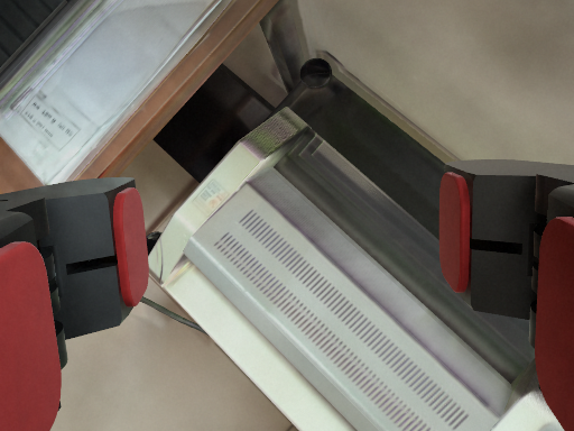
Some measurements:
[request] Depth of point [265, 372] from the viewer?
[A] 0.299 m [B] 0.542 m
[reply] B
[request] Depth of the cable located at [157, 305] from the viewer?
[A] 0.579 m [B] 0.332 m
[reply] A
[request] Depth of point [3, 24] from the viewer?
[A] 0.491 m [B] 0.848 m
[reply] A
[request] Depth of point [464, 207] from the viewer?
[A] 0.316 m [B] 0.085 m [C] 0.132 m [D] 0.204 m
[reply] C
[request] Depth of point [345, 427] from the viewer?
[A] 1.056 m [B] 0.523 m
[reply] B
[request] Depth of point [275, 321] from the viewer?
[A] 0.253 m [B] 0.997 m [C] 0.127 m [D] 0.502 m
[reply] D
